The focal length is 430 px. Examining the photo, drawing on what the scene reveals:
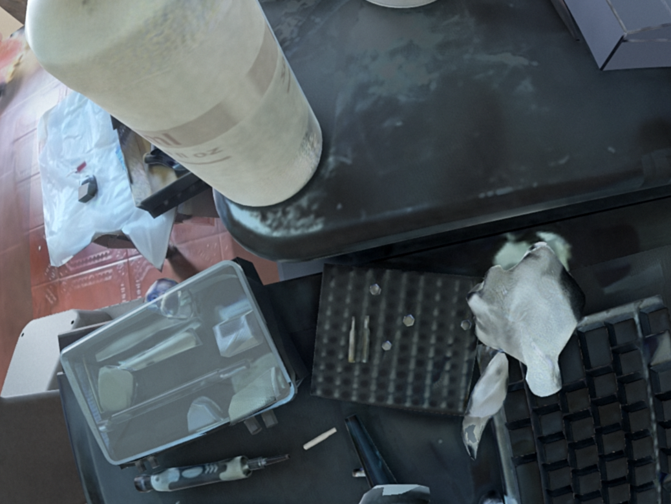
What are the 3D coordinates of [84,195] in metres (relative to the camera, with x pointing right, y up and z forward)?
(-0.465, 0.109, 0.693)

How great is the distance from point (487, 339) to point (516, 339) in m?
0.02

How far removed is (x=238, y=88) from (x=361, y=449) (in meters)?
0.21

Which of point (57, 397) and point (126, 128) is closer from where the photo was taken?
point (57, 397)

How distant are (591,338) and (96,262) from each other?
134.0 cm

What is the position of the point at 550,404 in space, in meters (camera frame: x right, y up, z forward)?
(0.134, -0.095, 0.231)

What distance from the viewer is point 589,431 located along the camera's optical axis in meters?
0.21

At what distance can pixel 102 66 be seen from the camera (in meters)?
0.09

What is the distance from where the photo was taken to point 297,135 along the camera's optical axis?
0.19m

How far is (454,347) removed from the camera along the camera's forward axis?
24.9 cm

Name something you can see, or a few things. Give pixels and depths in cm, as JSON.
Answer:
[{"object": "large white crumpled tissue", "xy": [547, 306], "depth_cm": 21.5}, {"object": "black handheld appliance", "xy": [353, 424], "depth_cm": 25.1}, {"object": "black bit holder", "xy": [418, 356], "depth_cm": 25.1}, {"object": "precision screwdriver", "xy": [184, 481], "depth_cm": 26.5}, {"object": "white plastic bottle", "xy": [116, 30], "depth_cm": 8.6}]

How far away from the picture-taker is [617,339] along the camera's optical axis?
210 mm

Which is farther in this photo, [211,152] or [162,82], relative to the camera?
[211,152]

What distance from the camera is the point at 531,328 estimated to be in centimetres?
21.6

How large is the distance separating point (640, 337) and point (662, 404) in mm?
46

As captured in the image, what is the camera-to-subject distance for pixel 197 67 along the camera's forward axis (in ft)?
0.37

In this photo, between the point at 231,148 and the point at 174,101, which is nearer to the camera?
the point at 174,101

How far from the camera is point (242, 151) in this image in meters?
0.17
